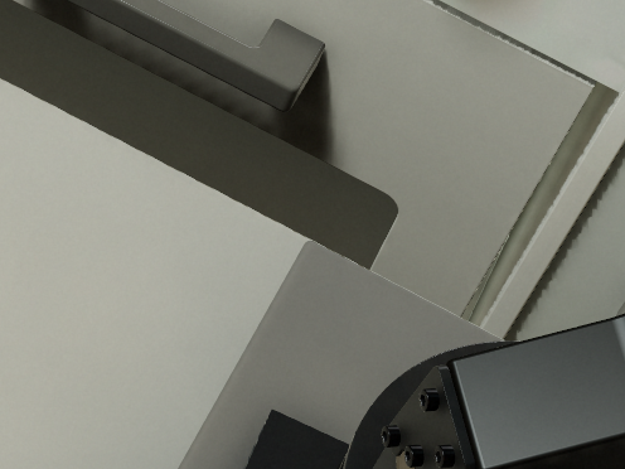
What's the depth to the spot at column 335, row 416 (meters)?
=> 0.597
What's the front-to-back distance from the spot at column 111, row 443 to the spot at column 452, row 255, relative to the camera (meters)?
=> 0.222
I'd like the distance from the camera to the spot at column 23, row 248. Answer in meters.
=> 0.609
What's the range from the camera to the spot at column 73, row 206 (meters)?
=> 0.623
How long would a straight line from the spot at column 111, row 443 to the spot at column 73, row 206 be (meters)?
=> 0.078
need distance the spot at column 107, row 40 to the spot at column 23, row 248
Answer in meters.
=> 0.200
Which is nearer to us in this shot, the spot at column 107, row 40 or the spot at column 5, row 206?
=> spot at column 5, row 206
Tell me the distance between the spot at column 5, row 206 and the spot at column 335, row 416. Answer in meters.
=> 0.111
